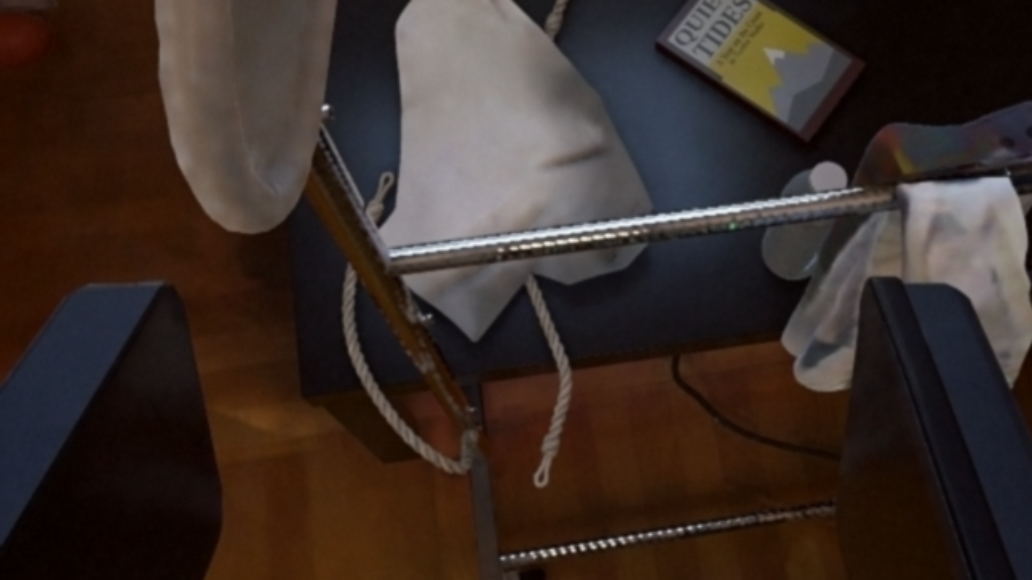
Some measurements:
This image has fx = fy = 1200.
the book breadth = 109 mm
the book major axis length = 184 mm
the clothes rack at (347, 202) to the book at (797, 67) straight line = 690 mm
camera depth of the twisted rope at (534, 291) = 1129 mm
